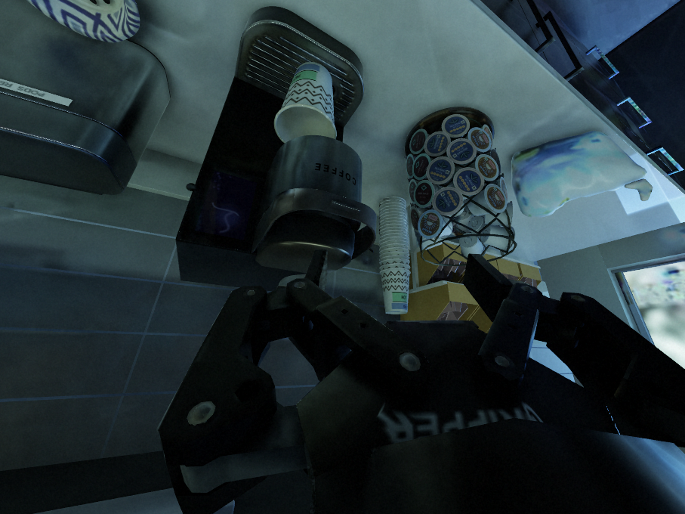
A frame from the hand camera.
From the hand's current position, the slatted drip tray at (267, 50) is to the left.
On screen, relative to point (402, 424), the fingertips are higher.
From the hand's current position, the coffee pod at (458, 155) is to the right.
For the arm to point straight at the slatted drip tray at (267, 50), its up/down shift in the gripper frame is 7.8 in up.
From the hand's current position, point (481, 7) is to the right.
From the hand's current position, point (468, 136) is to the right.
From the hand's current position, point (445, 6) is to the right.
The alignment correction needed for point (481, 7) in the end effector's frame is 6.5 in right and 10.0 in up.
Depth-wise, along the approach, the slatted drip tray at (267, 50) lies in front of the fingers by 11.7 in.
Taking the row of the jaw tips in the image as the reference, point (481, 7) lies above it.
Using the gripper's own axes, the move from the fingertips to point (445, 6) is 4.3 in right, 9.9 in up and 11.2 in forward.
